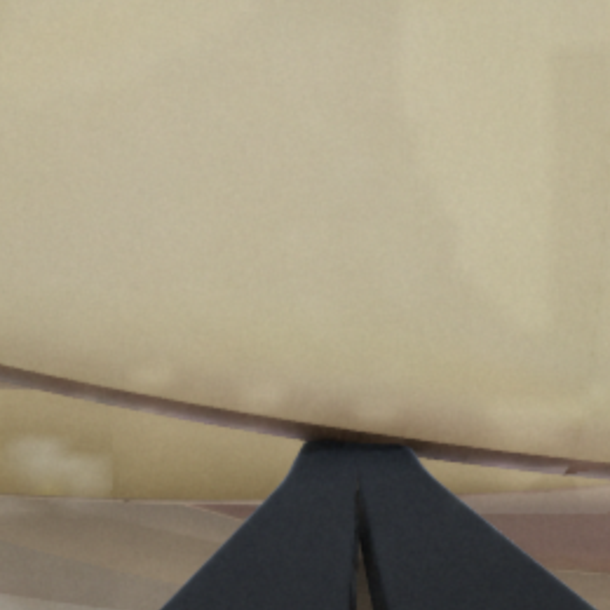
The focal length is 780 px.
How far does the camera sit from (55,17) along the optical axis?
0.09m

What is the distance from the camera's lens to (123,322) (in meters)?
0.09

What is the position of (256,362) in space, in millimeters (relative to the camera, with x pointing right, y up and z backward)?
(-5, -6, -87)

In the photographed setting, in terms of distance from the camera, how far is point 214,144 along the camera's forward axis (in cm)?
9.0

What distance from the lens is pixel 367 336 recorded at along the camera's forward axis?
8.6cm

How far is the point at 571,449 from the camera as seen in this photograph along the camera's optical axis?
0.09m

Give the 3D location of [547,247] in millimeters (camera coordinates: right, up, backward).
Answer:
(28, 7, -87)

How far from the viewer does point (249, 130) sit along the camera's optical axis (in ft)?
0.29

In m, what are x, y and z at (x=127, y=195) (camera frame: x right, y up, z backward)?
(-0.021, 0.013, -0.090)

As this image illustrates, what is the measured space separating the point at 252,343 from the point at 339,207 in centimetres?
1.8

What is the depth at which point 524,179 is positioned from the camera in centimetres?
8.8

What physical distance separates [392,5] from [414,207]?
26mm

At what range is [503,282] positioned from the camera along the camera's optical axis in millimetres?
86

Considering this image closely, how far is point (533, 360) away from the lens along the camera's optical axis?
0.279 ft
